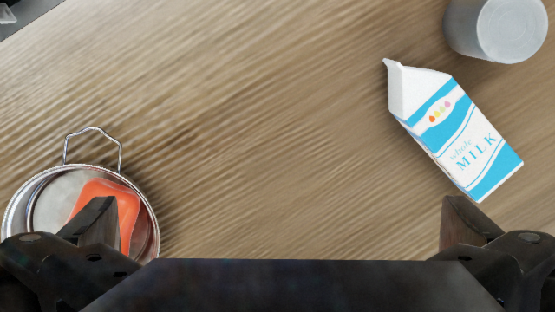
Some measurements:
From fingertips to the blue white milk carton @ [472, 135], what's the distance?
10.0 inches.
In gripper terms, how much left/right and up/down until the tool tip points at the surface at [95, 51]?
4.6 inches to the left and 1.4 inches up.
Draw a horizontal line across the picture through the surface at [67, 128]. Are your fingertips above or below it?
Below.
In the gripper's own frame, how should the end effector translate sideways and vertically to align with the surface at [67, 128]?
5.5 inches to the left and 0.6 inches down.
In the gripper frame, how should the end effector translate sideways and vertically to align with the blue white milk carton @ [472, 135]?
4.8 inches to the right and 0.6 inches down.
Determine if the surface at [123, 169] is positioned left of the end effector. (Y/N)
Y.
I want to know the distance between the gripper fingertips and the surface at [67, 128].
11.1 inches.
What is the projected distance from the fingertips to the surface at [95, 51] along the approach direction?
9.6 inches.
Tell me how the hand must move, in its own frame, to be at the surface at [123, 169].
4.1 inches to the left, 1.7 inches down and 9.7 inches forward.
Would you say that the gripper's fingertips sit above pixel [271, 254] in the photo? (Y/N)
Y.
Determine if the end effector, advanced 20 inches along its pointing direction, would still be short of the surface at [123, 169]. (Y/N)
N.
